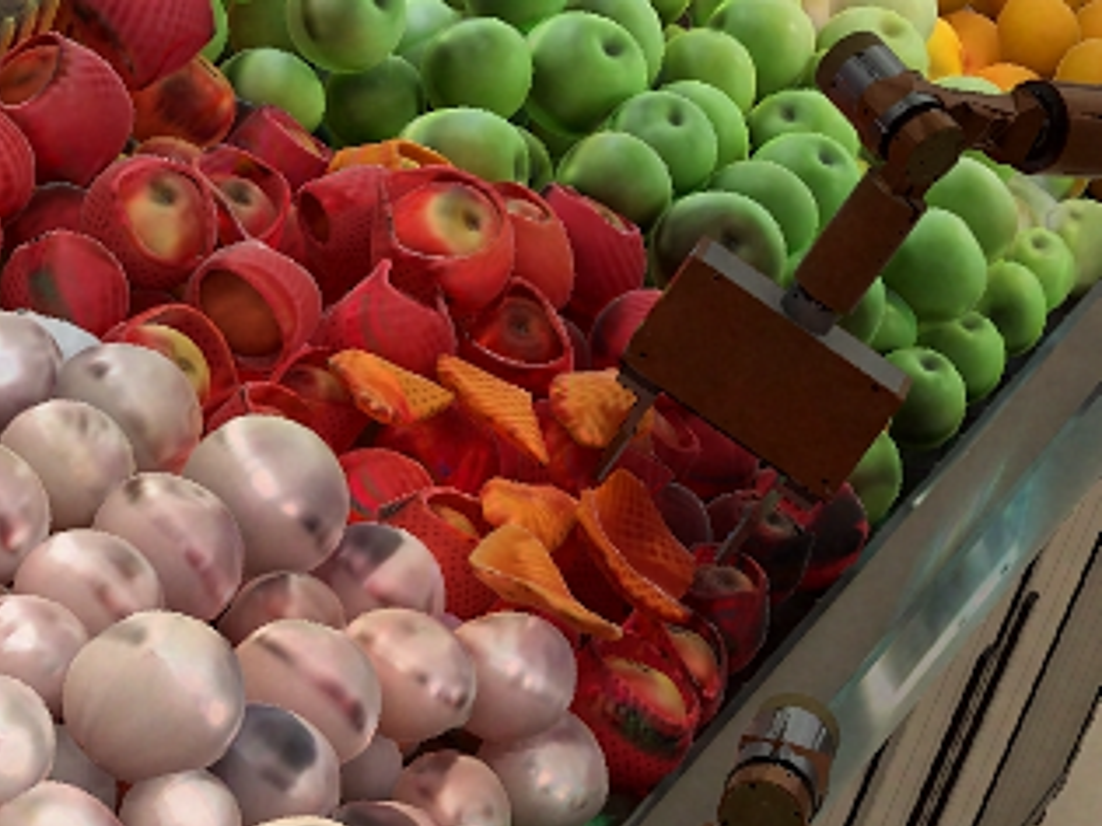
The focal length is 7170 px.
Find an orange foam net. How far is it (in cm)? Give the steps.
Location: (655, 593)
Edges: (596, 490), (687, 622)
Size in the image = √((687 - 596)² + (622 - 490)²) = 160 px
True size ≈ 10.1 cm
Depth = focal length × true size / size in the image = 7170 × 10.1 / 160 = 452.6 cm
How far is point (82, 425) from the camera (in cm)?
421.3
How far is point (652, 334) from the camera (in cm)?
436.1
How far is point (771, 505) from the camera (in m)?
4.391
